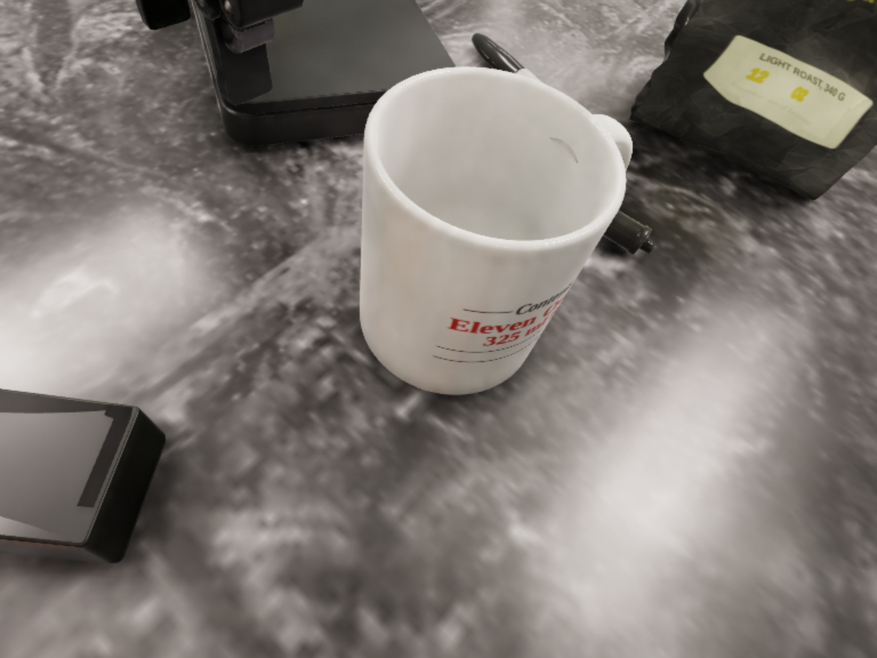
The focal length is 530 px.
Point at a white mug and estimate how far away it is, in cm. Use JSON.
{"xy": [469, 182], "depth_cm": 22.3}
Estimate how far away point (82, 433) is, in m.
0.166
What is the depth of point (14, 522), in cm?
15.0
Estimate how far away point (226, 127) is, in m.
0.275
